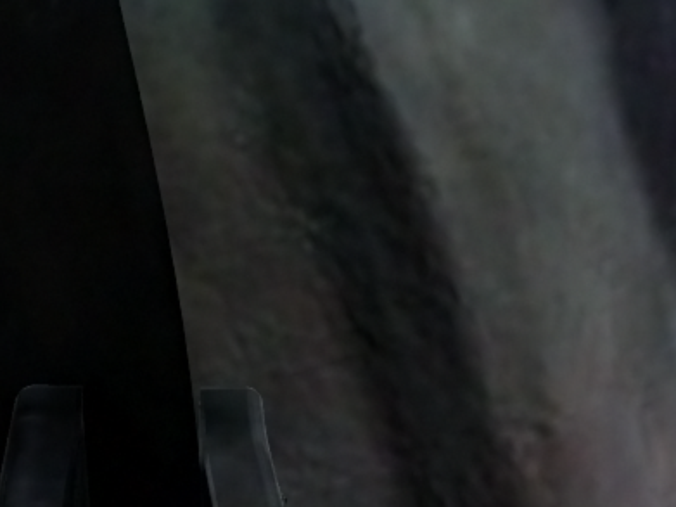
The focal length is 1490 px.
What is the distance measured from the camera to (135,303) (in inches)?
6.01

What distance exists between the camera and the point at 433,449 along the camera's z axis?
0.195 meters

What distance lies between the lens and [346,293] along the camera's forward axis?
7.57 inches

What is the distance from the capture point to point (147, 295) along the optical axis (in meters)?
0.151

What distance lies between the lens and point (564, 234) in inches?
6.87

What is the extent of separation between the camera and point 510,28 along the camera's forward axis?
171 millimetres

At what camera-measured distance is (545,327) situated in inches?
7.03

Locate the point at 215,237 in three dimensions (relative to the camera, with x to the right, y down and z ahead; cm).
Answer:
(-1.6, -0.2, 19.7)

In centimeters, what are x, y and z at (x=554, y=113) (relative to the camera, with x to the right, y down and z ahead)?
(2.4, -1.5, 17.1)

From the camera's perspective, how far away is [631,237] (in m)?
0.173

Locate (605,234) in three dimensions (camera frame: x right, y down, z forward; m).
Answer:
(0.030, -0.002, 0.173)

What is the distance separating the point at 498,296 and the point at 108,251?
0.164ft

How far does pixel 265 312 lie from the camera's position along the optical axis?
19.9 cm
